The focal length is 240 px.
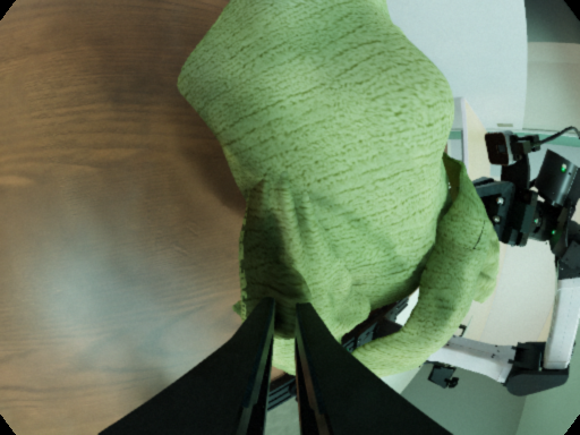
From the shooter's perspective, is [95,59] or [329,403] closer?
[329,403]

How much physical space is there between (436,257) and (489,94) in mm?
1315

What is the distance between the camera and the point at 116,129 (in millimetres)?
189

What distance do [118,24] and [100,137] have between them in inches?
5.36

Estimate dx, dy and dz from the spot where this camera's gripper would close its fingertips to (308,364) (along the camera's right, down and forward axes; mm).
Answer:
(6, -4, -46)

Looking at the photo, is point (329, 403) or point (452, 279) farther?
point (452, 279)

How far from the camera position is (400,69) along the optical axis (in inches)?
2.51

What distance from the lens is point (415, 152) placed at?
7.7 cm

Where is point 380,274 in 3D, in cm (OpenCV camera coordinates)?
(4.5, 2.8, 11.2)

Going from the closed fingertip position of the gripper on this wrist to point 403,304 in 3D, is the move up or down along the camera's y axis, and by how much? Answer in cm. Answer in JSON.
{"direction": "down", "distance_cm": 21.7}

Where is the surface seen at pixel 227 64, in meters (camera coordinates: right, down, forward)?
(-0.026, -0.063, 0.082)

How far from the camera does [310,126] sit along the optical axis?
80 millimetres

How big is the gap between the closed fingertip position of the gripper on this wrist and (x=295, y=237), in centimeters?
2.9

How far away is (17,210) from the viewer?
129 mm

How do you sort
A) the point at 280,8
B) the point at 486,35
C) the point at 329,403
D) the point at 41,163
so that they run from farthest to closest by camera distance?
1. the point at 486,35
2. the point at 41,163
3. the point at 280,8
4. the point at 329,403

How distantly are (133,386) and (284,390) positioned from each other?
26.5 centimetres

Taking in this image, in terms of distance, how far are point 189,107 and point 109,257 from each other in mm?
186

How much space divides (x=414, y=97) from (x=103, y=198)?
262 mm

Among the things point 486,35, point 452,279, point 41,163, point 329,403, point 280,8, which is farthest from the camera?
point 486,35

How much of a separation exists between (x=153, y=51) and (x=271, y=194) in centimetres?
24.5

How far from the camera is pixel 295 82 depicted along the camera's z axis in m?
0.076

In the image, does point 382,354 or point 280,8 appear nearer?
point 280,8

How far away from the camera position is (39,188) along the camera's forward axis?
14.4 cm

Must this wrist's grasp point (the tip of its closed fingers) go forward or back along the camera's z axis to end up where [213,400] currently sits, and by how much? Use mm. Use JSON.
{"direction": "back", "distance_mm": 60}

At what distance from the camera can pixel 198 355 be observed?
27.8 cm

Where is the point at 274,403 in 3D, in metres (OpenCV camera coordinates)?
(-0.029, 0.347, 0.356)

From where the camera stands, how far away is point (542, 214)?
18.8cm
